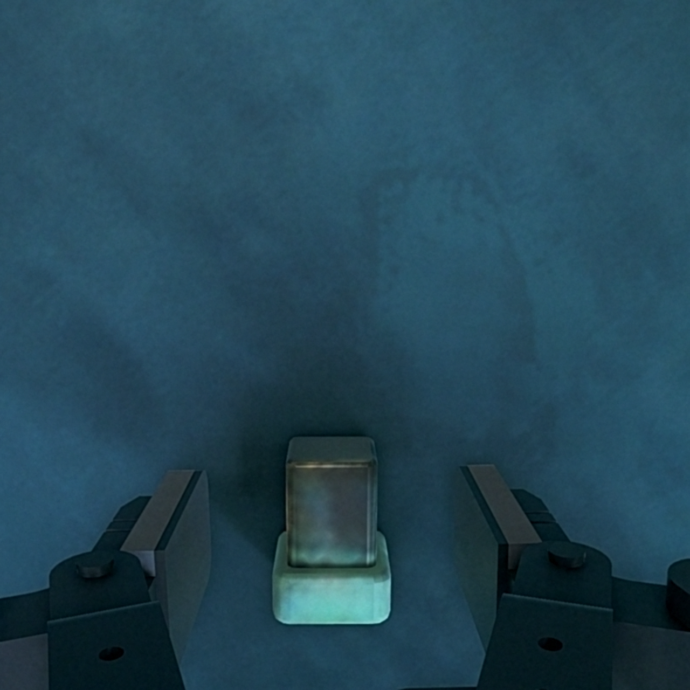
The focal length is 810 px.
In camera coordinates, the spot at pixel (580, 288) has a depth of 17 cm.
From the viewpoint of this photo, the spot at pixel (260, 14) is 16 cm away.
The spot at pixel (473, 138) has a depth from the camera of 16 cm.
The distance from the camera to the spot at pixel (132, 136) comes out to 16 cm.
A straight line from the spot at pixel (132, 136) to the spot at pixel (260, 14) would be 3 cm long.
In this image, the depth of the spot at pixel (662, 403) is roughly 17 cm.
